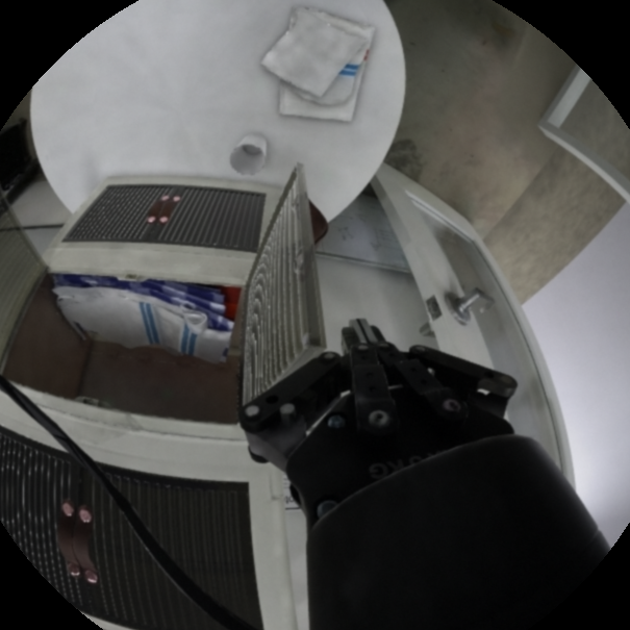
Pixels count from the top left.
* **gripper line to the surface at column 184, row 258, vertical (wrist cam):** 3 cm up
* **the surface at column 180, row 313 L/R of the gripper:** left
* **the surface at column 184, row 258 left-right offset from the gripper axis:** 21 cm to the left
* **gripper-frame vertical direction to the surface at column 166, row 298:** down
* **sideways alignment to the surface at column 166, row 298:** 25 cm to the left
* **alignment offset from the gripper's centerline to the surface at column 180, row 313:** 23 cm to the left, 6 cm down
